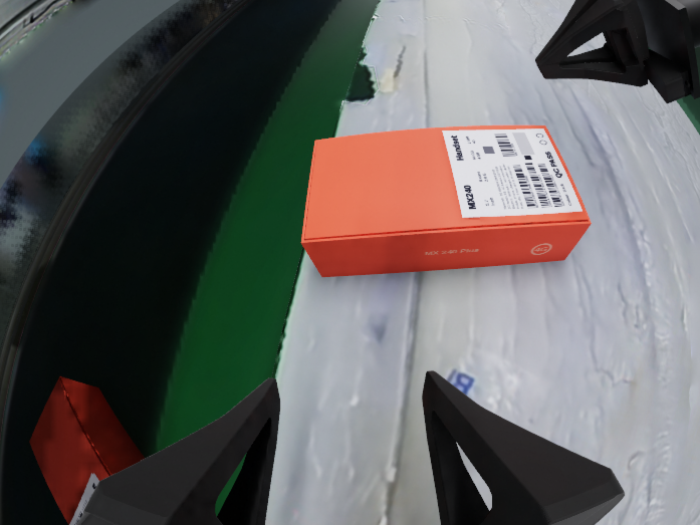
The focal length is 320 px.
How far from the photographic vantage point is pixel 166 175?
351mm

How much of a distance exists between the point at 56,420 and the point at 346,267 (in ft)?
0.912

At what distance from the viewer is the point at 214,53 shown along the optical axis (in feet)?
1.747

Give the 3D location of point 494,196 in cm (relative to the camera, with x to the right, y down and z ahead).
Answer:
(8.6, -3.9, 17.6)

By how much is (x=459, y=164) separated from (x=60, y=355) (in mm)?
443

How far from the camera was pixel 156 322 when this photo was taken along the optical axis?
0.252 metres

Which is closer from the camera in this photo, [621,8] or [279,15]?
[621,8]

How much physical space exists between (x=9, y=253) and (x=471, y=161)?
77.1cm

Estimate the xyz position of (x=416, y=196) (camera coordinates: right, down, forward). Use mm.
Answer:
(39, -39, 187)

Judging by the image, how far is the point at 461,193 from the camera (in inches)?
7.10

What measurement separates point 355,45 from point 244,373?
466mm

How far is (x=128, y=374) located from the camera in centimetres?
23.3

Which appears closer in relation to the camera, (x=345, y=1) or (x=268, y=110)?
(x=268, y=110)

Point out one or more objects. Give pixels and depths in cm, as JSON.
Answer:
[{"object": "red box", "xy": [86, 404], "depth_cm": 19.1}]

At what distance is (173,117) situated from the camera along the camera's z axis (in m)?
0.424

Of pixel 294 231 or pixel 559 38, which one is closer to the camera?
pixel 559 38

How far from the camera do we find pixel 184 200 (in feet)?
1.046

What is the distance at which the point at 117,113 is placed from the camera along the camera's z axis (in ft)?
1.623
